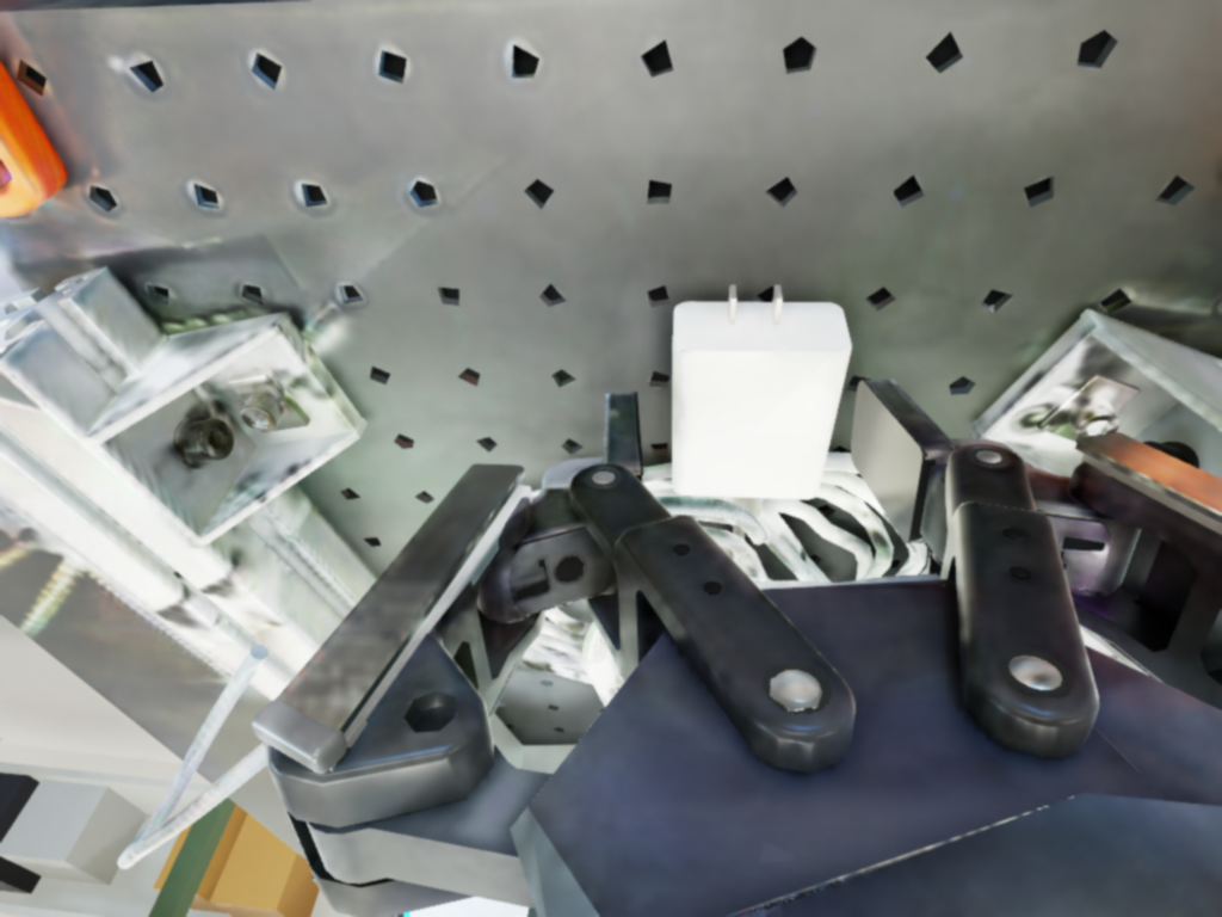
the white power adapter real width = 3.7 centimeters
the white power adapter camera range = 17.0 centimeters
